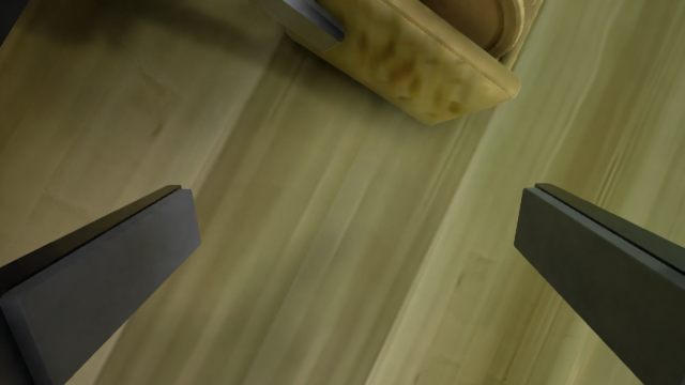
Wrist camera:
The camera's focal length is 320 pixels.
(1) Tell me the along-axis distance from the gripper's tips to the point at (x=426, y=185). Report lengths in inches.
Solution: Around 4.5 inches to go.
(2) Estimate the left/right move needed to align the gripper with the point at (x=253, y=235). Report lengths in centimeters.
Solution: It's 5.6 centimeters left.
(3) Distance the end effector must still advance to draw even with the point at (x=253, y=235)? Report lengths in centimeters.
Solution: 7.5 centimeters.
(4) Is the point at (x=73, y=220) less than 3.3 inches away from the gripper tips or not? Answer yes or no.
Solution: No.
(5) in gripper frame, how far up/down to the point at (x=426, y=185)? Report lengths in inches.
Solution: You'd move 1.1 inches down.
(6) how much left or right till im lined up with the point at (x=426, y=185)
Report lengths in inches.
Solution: Roughly 1.8 inches right.
